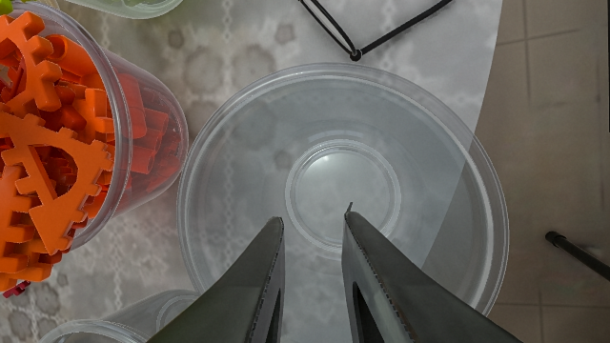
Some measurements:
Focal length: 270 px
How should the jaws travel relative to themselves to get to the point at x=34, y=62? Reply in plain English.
13.1 centimetres left, 3.5 centimetres up and 7.7 centimetres forward to get there.
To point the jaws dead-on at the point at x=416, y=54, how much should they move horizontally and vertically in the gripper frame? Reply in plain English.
7.1 centimetres right and 3.2 centimetres up to line up with the point at x=416, y=54.
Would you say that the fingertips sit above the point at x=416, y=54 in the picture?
No.
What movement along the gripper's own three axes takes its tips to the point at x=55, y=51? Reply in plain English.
Should be 14.1 centimetres left, 3.7 centimetres up and 10.2 centimetres forward.
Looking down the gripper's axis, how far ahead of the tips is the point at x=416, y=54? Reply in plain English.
Still 13.1 centimetres.
